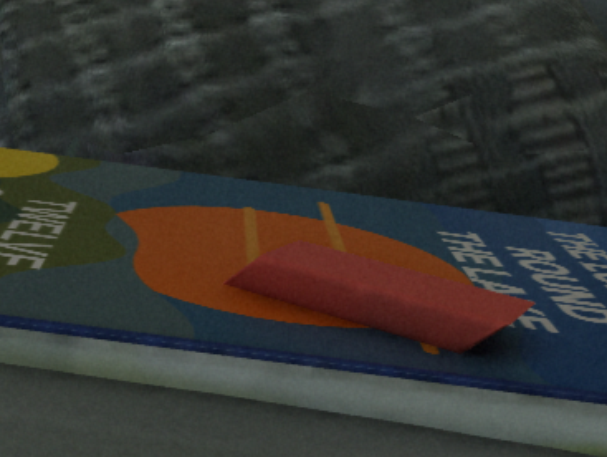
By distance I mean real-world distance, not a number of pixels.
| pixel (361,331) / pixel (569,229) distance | 160 millimeters. |
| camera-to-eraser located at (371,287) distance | 255 millimeters. |
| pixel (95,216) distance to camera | 317 millimeters. |
